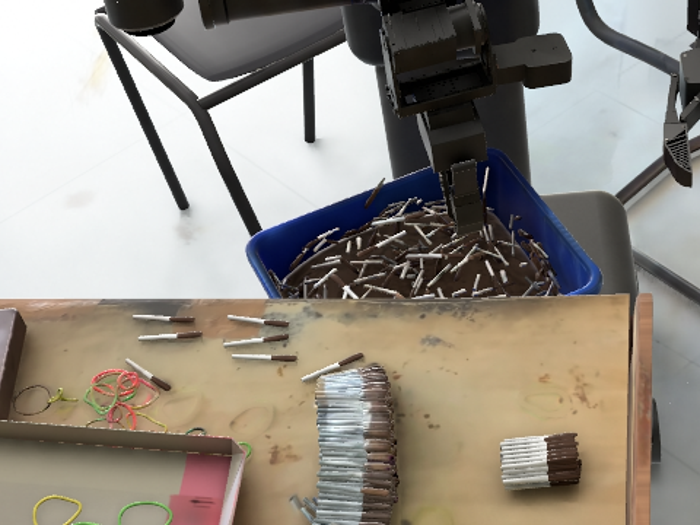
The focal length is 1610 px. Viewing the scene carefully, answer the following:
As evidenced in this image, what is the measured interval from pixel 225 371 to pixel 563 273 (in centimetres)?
44.2

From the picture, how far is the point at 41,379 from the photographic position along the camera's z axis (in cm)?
162.7

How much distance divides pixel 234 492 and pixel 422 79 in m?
0.430

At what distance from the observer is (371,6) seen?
187.2 cm

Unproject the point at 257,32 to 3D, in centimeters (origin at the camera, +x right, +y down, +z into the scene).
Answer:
(-14.8, -36.8, 258.0)

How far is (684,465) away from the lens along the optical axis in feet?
8.086

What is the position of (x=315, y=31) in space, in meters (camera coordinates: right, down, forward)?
(-0.055, -0.368, 2.564)

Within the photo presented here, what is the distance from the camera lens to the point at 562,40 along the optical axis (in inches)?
60.54

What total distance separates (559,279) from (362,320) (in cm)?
31.9

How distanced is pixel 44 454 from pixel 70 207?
1.692m

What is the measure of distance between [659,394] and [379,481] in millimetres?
1238

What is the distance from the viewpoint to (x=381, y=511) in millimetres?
1432

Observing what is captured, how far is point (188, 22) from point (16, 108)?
0.940 metres

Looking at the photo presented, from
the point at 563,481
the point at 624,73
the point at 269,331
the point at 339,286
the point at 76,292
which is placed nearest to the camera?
the point at 563,481

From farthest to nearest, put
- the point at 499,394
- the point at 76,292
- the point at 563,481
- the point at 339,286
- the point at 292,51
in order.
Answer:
the point at 76,292, the point at 292,51, the point at 339,286, the point at 499,394, the point at 563,481

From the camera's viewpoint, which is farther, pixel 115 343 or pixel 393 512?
pixel 115 343

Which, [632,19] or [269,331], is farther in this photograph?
[632,19]

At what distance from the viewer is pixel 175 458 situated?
1508mm

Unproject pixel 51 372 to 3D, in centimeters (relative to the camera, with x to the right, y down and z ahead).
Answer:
(-30.2, 11.1, 163.2)

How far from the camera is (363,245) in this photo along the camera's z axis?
1.892 meters

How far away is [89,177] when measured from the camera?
3.226 metres

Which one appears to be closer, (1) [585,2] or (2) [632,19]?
(1) [585,2]

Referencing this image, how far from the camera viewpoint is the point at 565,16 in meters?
3.395
